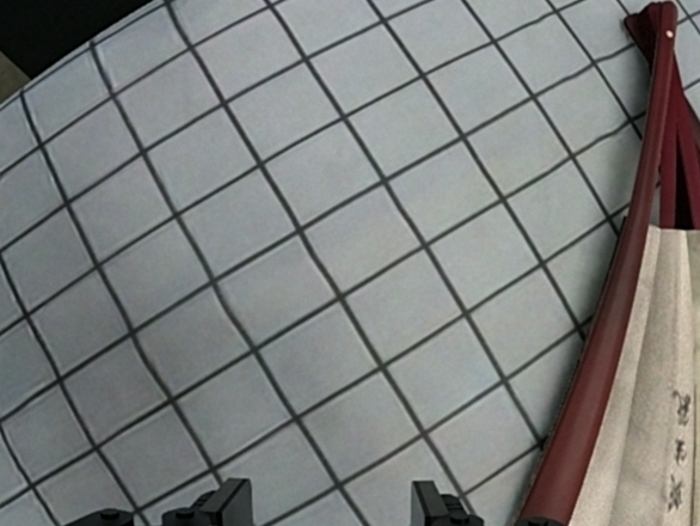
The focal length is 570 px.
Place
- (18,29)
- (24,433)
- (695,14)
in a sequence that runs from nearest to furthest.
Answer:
(24,433) < (695,14) < (18,29)

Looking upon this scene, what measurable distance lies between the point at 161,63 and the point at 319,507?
23.6 centimetres

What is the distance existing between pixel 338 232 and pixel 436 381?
8.4cm

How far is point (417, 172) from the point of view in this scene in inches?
10.75

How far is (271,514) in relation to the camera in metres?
0.250

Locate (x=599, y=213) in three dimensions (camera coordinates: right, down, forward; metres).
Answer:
(0.130, -0.027, 0.276)

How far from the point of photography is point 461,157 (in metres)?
0.276

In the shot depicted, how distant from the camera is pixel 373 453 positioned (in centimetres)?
25.5

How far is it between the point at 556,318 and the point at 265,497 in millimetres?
166

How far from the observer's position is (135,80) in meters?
0.271

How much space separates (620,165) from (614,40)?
0.079 metres

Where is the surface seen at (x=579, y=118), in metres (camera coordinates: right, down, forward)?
(0.123, -0.079, 0.281)

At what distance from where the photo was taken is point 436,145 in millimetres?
276

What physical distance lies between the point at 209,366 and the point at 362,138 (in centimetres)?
13.2

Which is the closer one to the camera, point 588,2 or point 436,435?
point 436,435

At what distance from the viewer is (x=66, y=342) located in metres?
0.255

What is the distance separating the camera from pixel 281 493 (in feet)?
0.824

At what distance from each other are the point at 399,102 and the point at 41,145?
190mm

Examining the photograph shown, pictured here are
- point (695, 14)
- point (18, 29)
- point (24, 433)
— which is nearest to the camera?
point (24, 433)

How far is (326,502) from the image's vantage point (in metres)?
0.252

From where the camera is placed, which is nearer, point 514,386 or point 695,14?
point 514,386

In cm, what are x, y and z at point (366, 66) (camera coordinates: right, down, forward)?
(0.8, -10.1, 27.9)

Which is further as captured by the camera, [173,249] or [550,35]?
[550,35]
